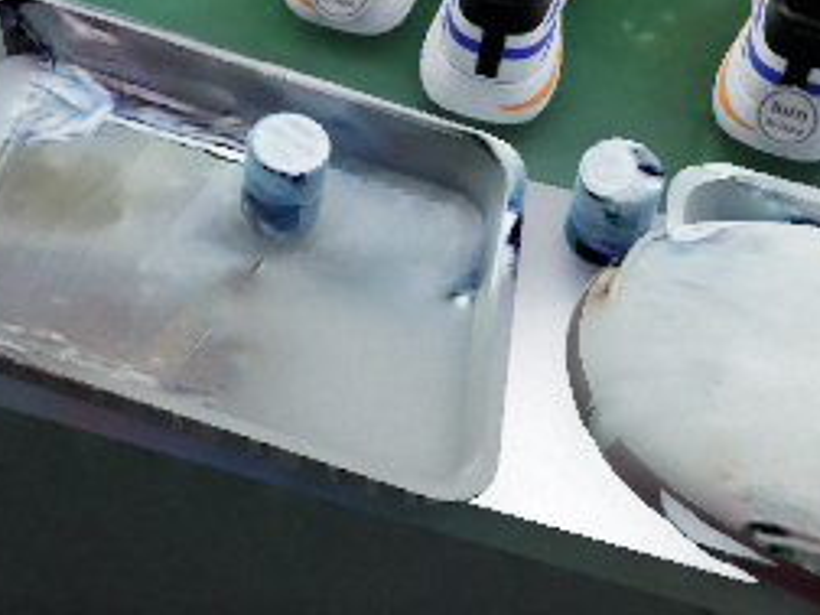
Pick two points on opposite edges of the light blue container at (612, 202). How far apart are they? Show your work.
Actual span: about 7.4 cm
Endpoints: (592, 262), (632, 143)
Span in the image = sqrt((632 - 592)^2 + (262 - 143)^2) = 126 px
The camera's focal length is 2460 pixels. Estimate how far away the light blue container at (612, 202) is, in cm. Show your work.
Depth = focal length * actual span / span in the image = 2460 * 7.4 / 126 = 144.5 cm
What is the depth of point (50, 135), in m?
1.485
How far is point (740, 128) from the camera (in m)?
1.531
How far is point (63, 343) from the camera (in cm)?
138.3
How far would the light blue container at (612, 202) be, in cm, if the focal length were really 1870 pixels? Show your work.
Depth = focal length * actual span / span in the image = 1870 * 7.4 / 126 = 109.8 cm
